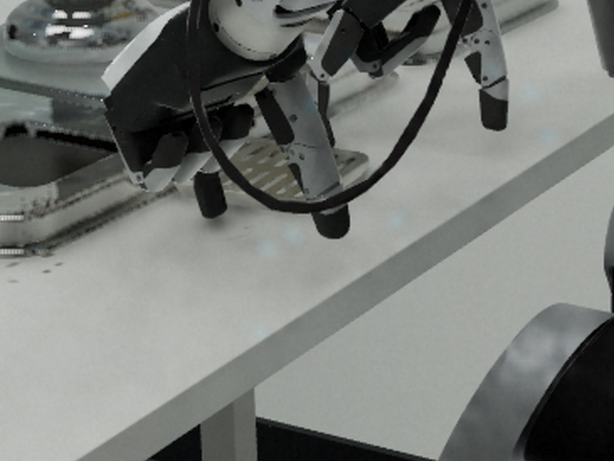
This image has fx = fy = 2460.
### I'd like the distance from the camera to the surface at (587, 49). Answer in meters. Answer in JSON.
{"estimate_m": 1.83}

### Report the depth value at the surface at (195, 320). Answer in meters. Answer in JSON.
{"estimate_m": 1.36}

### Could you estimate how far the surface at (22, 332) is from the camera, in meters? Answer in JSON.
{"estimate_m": 1.35}

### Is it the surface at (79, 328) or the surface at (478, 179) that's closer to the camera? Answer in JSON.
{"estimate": "surface at (79, 328)"}

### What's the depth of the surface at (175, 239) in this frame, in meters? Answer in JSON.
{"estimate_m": 1.48}

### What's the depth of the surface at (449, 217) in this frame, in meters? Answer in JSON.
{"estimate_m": 1.50}

